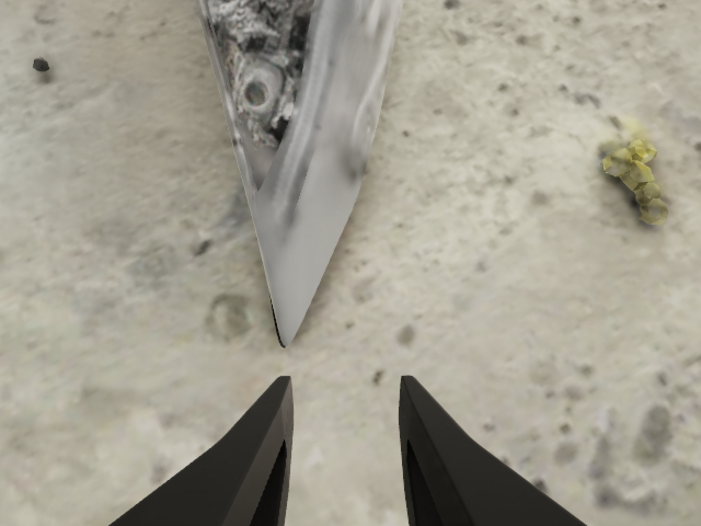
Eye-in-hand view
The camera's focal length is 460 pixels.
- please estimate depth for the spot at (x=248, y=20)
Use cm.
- Around 19.8 cm
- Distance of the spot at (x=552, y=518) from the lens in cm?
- Around 5.6 cm
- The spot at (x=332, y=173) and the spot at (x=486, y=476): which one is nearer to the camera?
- The spot at (x=486, y=476)
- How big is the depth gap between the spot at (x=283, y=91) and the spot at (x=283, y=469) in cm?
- Around 10.2 cm
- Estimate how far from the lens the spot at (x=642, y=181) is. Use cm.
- Around 24.7 cm
